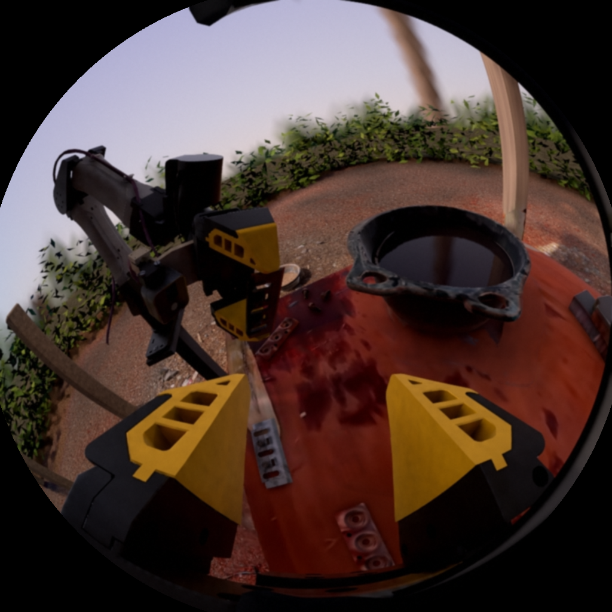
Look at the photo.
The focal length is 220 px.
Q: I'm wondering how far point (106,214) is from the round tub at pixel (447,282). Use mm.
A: Roughly 570 mm.
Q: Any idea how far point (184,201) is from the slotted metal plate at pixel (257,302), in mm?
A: Roughly 166 mm.
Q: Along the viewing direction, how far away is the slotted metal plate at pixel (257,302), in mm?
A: Roughly 175 mm.
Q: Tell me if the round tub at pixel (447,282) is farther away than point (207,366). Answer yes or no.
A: No.
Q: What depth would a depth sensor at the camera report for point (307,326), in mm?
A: Roughly 333 mm.
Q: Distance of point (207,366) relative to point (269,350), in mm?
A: Roughly 315 mm.
